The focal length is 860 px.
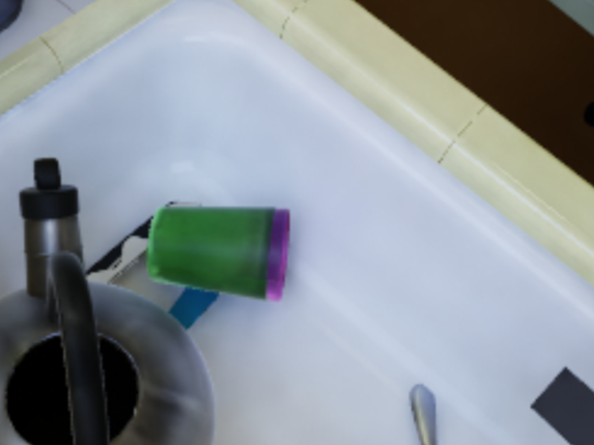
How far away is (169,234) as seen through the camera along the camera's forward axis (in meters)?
0.655

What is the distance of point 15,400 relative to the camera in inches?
24.69

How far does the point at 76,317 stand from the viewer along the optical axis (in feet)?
1.404

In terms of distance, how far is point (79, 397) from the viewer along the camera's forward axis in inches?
16.42

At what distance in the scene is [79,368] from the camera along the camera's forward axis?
0.419 m

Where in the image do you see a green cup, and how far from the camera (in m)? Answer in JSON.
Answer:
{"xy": [278, 261], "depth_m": 0.643}

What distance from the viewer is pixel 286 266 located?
715mm

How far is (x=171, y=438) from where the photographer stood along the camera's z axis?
528 millimetres
